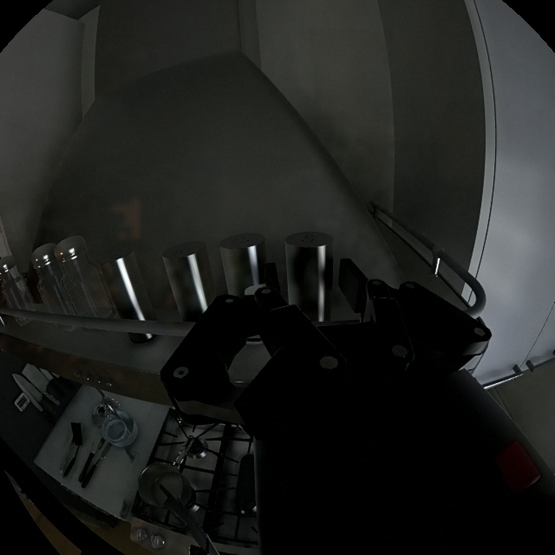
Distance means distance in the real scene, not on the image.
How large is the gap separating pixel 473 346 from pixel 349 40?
2.150 ft

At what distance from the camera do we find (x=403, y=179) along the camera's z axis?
462mm

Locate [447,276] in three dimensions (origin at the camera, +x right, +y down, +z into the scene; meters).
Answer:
(0.269, -0.002, 0.324)

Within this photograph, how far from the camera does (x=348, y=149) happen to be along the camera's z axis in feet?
1.64

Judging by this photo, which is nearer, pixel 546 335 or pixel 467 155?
pixel 467 155

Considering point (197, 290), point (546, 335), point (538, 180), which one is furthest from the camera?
point (546, 335)

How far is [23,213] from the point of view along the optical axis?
0.34 m

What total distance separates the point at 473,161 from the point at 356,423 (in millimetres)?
351

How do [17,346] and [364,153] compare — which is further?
[364,153]

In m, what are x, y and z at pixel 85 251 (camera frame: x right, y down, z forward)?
(-0.186, -0.026, 0.186)

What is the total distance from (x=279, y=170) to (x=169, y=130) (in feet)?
0.50

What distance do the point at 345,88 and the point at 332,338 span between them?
0.58 metres

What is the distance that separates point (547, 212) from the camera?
0.678 ft

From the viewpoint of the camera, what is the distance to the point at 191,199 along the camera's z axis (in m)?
0.24

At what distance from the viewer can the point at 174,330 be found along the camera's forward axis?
0.16 m

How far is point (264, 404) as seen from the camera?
0.07 m

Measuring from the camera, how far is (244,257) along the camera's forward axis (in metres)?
0.15
